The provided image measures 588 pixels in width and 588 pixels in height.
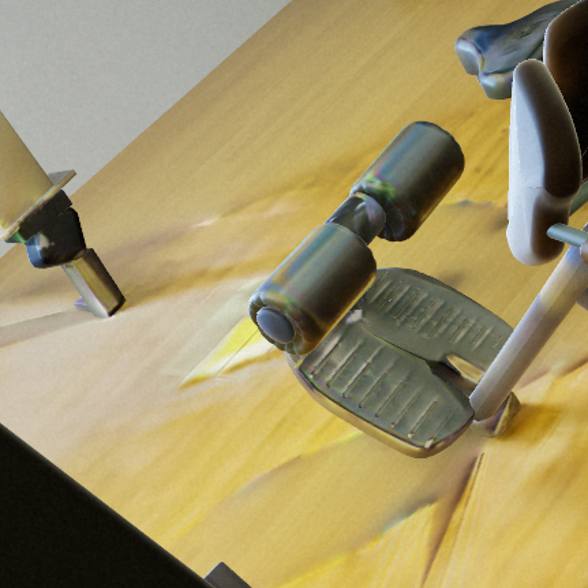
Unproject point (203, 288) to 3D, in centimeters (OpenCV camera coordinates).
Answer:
(-27.5, -1.6, 371.1)

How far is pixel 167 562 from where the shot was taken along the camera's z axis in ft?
3.290

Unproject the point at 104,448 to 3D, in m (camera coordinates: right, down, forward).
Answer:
(-0.502, 0.409, 3.193)

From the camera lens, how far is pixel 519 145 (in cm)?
160.3

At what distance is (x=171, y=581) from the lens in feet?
3.249

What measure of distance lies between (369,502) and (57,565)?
141.2cm

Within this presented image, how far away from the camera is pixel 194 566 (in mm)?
2505

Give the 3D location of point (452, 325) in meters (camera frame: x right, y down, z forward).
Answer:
(0.313, 0.062, 2.379)

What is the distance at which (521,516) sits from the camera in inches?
81.69

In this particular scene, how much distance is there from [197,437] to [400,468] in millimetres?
729

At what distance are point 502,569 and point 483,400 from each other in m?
0.349

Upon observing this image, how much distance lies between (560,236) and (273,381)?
1529 millimetres

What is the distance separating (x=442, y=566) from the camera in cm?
208.0

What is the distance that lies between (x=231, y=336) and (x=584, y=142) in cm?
168.4

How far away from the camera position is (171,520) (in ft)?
8.884

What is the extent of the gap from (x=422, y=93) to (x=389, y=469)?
194.6cm

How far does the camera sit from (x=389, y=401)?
89.17 inches

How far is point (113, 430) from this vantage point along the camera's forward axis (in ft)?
10.658
